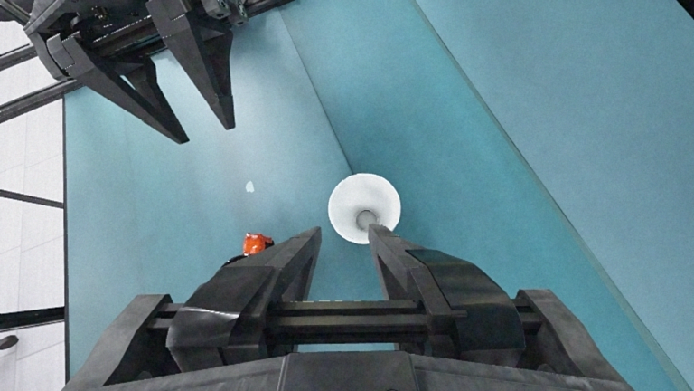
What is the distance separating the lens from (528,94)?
0.316m

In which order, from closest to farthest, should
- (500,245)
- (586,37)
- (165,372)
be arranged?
(165,372) → (586,37) → (500,245)

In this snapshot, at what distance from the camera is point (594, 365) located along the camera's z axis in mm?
70

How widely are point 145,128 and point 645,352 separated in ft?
2.543

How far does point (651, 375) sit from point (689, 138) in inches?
10.15

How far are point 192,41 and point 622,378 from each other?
25.9 centimetres

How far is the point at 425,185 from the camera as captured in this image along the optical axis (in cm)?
35.7

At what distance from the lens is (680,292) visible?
23.9 cm

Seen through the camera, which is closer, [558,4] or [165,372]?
[165,372]

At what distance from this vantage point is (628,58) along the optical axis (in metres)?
0.215

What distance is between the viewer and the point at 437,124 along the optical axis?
382mm

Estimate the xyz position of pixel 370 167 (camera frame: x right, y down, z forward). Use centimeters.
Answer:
(3.6, -4.2, 37.4)

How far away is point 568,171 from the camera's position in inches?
11.76

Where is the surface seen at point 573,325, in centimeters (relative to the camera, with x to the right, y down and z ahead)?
(7.1, 4.1, 7.8)

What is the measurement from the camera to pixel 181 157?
416 millimetres

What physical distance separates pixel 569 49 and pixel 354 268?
0.343 metres

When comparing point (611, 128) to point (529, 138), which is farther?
point (529, 138)

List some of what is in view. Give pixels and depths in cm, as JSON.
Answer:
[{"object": "white cup", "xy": [364, 185], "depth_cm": 30.8}]
